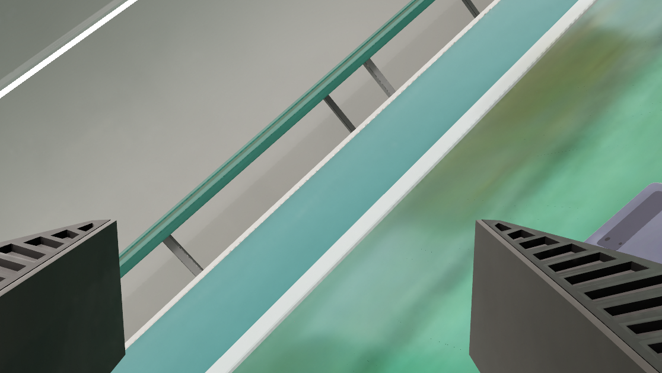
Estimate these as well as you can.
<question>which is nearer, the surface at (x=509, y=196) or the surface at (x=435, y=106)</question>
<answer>The surface at (x=509, y=196)</answer>
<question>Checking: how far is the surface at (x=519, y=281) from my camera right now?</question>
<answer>77 millimeters</answer>
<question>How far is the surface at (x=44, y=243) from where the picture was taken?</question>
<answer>85 millimeters</answer>
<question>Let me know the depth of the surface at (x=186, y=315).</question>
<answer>657 millimeters</answer>
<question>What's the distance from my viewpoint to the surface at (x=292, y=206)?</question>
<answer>751 millimeters</answer>
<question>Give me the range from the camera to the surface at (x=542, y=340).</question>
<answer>69 millimeters</answer>
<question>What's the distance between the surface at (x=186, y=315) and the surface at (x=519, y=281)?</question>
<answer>635 millimeters</answer>
